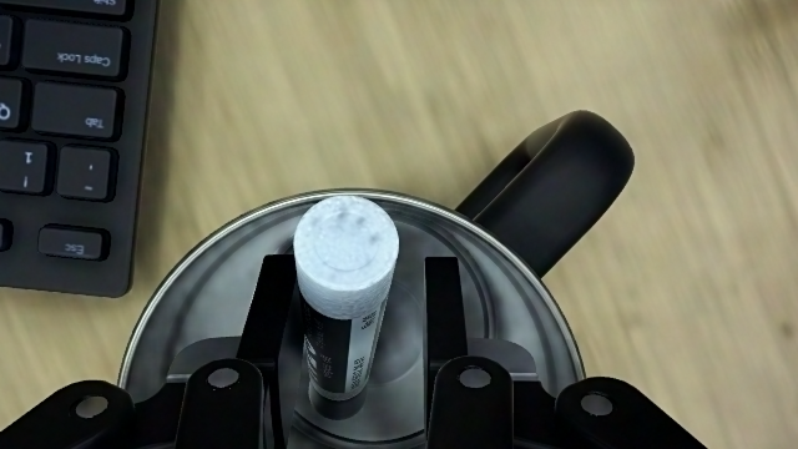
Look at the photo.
Where does the point at (379, 440) sit relative to the end effector, in its frame, along all three axes?
(a) right: 0.1 inches, down: 3.4 inches and forward: 1.7 inches
(b) right: 0.1 inches, up: 3.4 inches and forward: 1.7 inches
Answer:
(a) right: 0.1 inches, down: 3.4 inches and forward: 1.7 inches
fingertips to the point at (743, 85), forward component along the gripper's pointing direction only?
(a) 2.3 inches
(b) 4.1 inches
Answer:
(b) 4.1 inches
fingertips—the point at (50, 225) distance?
(a) 6.7 inches
(b) 3.3 inches
(c) 4.7 inches
Answer:
(c) 4.7 inches
What lateral and vertical jog brings the TCP onto the line toward the point at (743, 85)?
(a) left: 4.8 inches and up: 0.6 inches
(b) right: 4.8 inches and up: 0.6 inches
Answer:
(b) right: 4.8 inches and up: 0.6 inches
